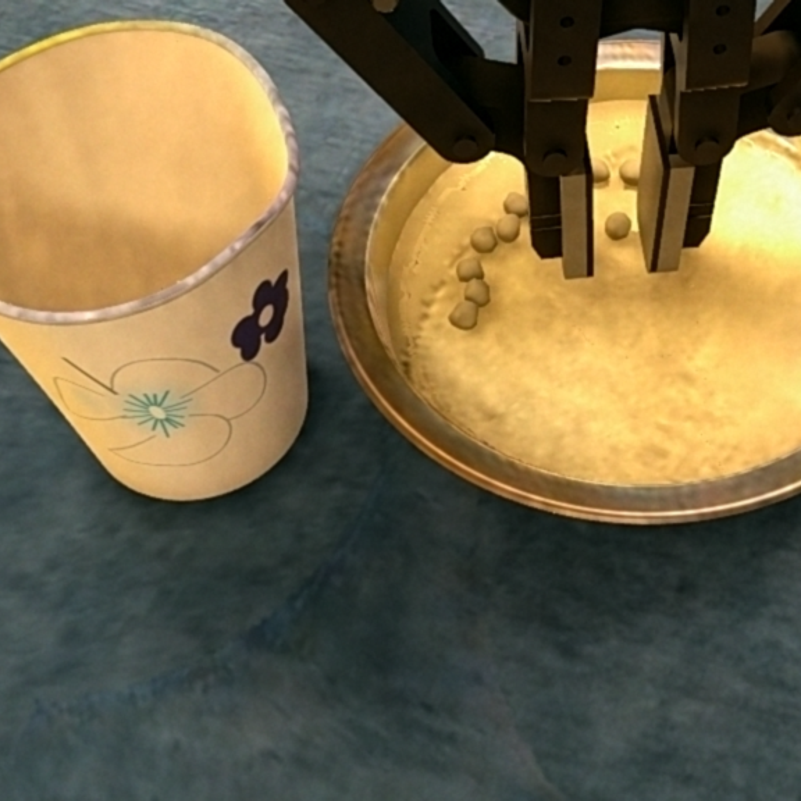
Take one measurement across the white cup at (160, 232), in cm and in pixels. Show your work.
Real span ≈ 7.0 cm
Edge pixels: (20, 362), (289, 114)
Apparent span = √((289 − 20)² + (362 − 114)²) = 366 px
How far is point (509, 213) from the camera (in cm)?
33.5
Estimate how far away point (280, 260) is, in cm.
27.1
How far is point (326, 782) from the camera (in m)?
0.282
